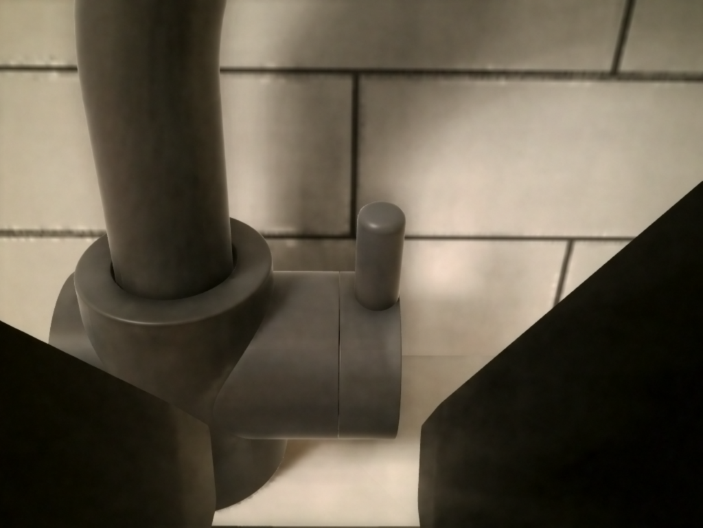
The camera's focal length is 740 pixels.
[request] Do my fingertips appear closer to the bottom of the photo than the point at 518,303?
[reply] yes
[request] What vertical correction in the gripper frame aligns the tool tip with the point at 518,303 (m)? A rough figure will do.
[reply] down: 0.02
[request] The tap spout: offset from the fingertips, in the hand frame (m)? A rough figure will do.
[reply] left: 0.02, up: 0.04, forward: 0.03
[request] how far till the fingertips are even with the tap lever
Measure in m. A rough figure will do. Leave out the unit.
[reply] 0.04
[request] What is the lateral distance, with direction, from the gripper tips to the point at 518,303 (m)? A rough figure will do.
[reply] right: 0.04
